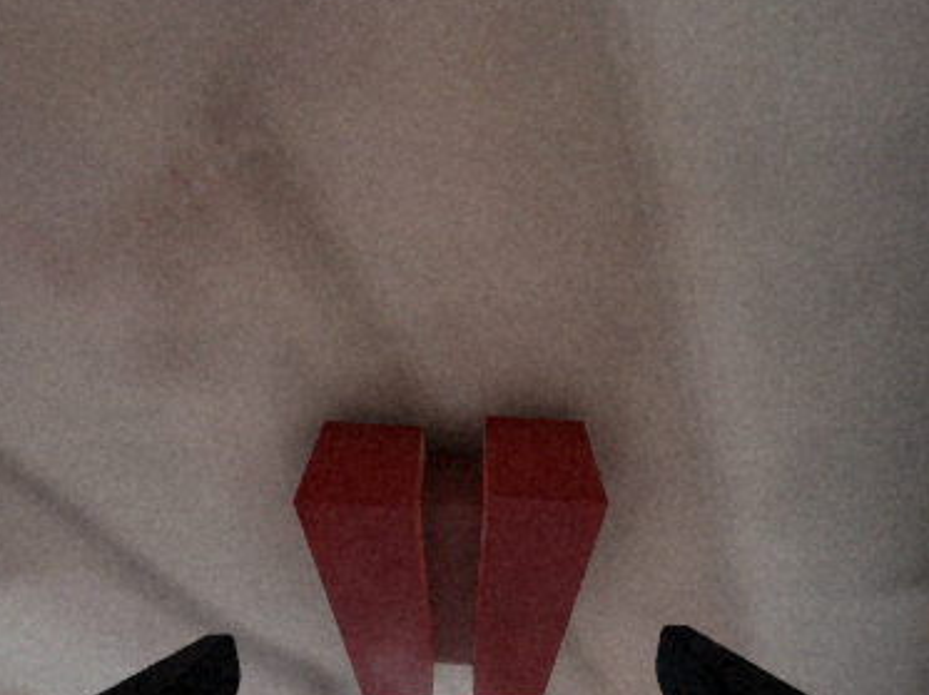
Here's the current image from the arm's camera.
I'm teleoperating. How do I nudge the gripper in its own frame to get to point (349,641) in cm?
1.9 cm to the left; 0.9 cm down; 1.0 cm forward.
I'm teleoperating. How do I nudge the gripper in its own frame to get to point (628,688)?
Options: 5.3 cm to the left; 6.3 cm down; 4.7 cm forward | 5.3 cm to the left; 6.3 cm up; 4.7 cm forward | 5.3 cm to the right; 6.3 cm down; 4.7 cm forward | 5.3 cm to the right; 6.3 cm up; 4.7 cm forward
5.3 cm to the right; 6.3 cm down; 4.7 cm forward
